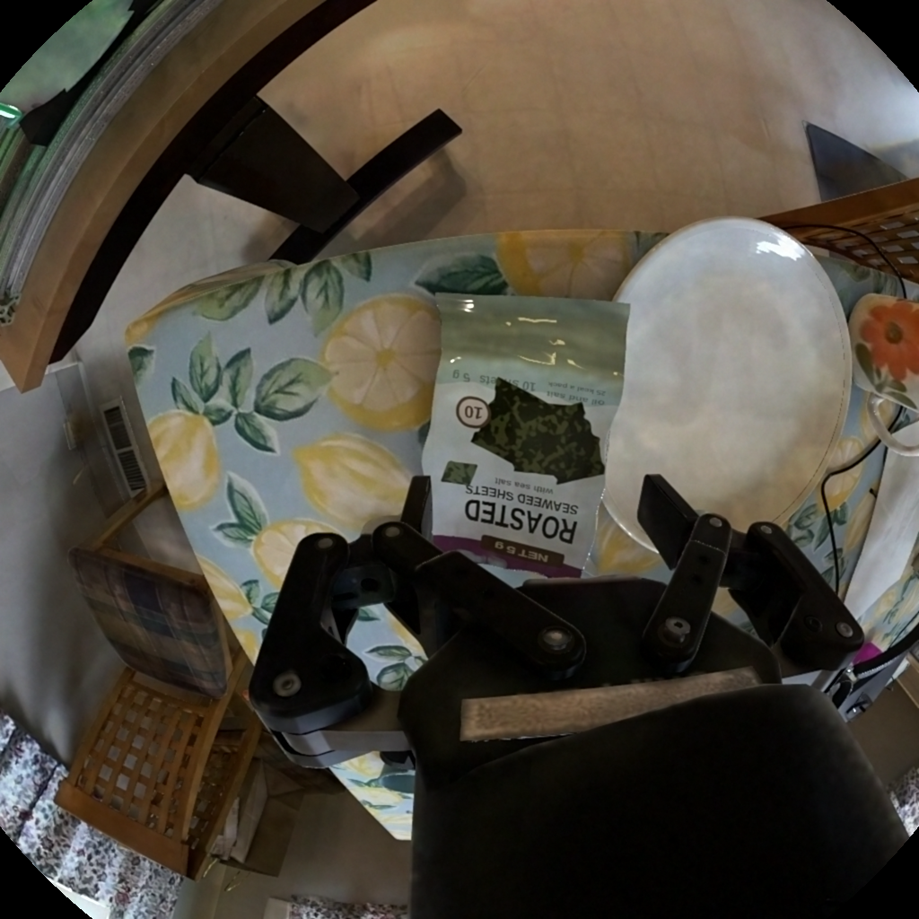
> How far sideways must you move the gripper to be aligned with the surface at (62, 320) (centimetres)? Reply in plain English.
Measured left/right from the fingertips, the surface at (62, 320) sits 40.7 centimetres to the left.
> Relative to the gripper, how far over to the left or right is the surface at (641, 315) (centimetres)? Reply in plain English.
Seen from the wrist camera, the surface at (641, 315) is offset from the fingertips by 6.4 centimetres to the right.
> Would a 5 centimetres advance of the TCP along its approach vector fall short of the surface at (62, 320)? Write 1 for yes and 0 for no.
1
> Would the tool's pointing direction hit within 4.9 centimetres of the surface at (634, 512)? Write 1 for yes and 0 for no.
0
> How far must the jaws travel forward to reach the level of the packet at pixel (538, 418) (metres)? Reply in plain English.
The approach depth from the fingertips to the packet at pixel (538, 418) is about 0.012 metres.
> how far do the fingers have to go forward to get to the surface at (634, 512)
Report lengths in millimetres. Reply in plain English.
In the gripper's forward direction, the gap from the tips to the surface at (634, 512) measures 47 millimetres.
